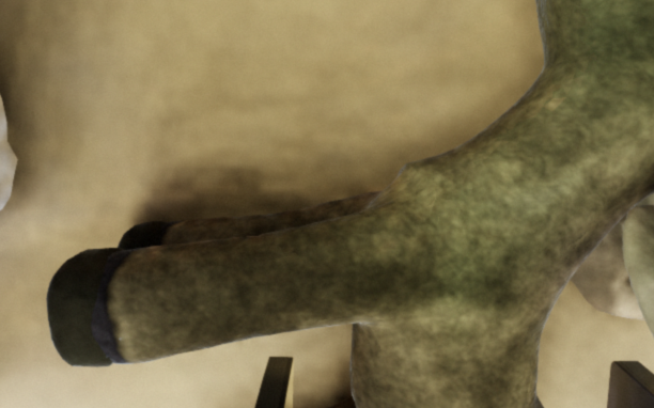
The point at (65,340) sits 12.3cm from the camera.
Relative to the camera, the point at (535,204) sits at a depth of 12.9cm.
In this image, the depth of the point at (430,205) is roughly 13.2cm.
